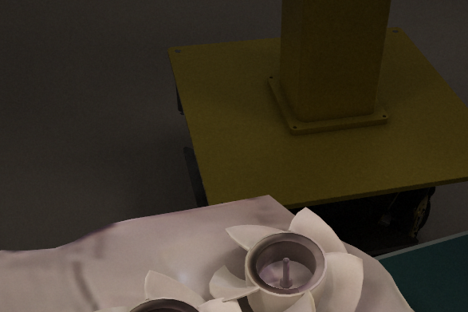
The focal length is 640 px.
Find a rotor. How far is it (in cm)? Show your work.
Location: (324, 284)
Opposite edges: (213, 296), (361, 258)
Apparent size = √((361 − 213)² + (296 − 258)²) = 153 px
Real size ≈ 4.4 cm
Depth = focal length × real size / apparent size = 640 × 4.4 / 153 = 18.4 cm
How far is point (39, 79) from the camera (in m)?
1.680
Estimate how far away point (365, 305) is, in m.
0.197
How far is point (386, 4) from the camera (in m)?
0.982
